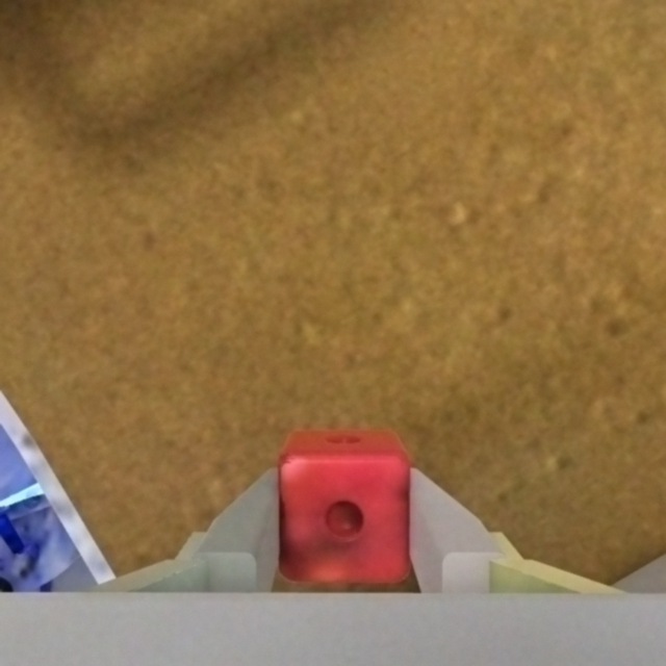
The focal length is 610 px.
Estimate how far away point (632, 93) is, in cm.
36.3
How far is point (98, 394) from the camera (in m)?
0.35
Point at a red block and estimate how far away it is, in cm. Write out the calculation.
Pixel: (329, 522)
Opposite edges: (343, 430), (343, 582)
Size in the image = 582 - 430 = 152 px
Physical size ≈ 4.1 cm
Depth = focal length * physical size / size in the image = 610 * 4.1 / 152 = 16.5 cm
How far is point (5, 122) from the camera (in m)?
0.35
